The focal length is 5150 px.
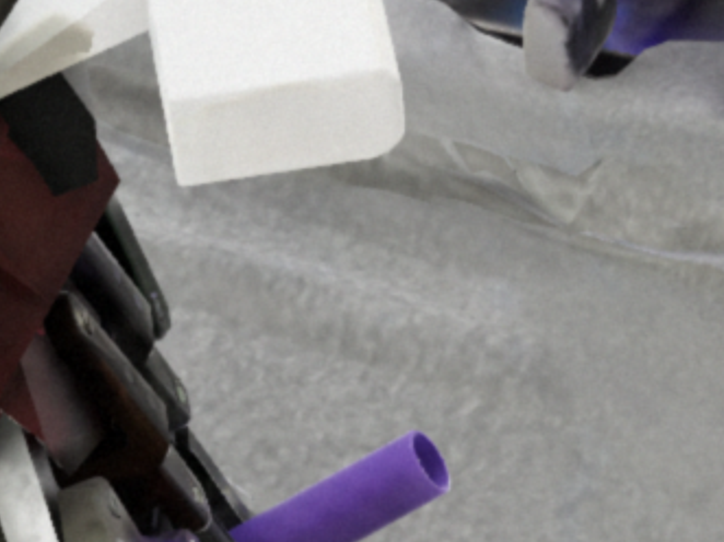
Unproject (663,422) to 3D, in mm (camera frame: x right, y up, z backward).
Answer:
(81, -41, -1378)

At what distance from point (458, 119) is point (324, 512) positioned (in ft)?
1.50

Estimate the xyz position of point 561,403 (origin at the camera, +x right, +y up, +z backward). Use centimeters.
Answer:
(5.3, -3.6, -138.0)

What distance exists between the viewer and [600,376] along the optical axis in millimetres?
1389

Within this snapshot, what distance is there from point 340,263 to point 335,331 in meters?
0.03

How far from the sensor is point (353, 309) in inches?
55.11

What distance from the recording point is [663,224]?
143.6 cm

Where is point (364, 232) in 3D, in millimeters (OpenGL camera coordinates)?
(1, 11, -1429)

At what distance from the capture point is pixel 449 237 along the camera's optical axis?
142.9 centimetres

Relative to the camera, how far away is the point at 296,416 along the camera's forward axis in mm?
1382

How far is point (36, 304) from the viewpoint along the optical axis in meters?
0.90

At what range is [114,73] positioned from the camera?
145.9 cm

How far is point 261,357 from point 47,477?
47.8 centimetres

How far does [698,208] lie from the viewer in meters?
1.43

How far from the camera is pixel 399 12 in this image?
1466 mm
